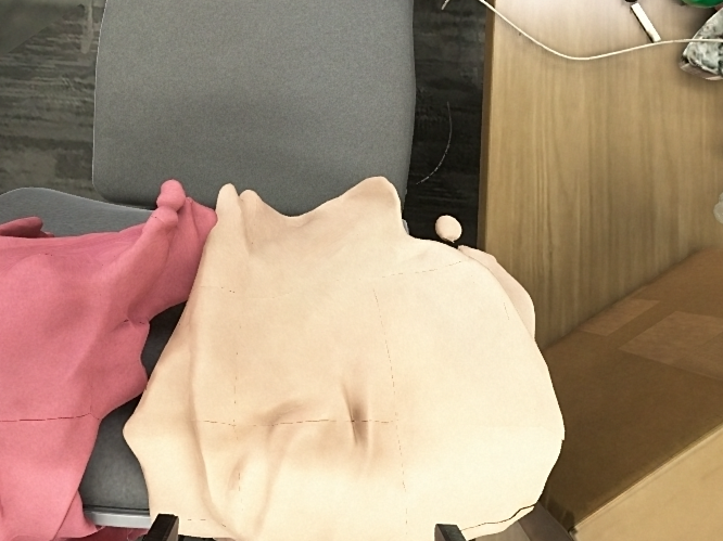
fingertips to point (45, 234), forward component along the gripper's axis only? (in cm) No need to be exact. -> 18cm
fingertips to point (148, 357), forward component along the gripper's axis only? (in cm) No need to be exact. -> 11cm
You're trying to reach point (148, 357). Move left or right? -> left
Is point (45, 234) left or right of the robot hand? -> left
